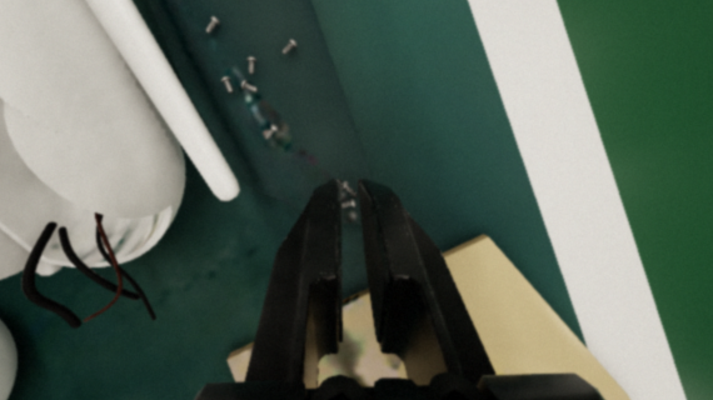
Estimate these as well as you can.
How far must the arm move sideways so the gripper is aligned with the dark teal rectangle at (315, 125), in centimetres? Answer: Roughly 1.5 centimetres to the left for the dark teal rectangle at (315, 125).
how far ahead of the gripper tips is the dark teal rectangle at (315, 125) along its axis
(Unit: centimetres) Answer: About 3.2 centimetres along the axis.
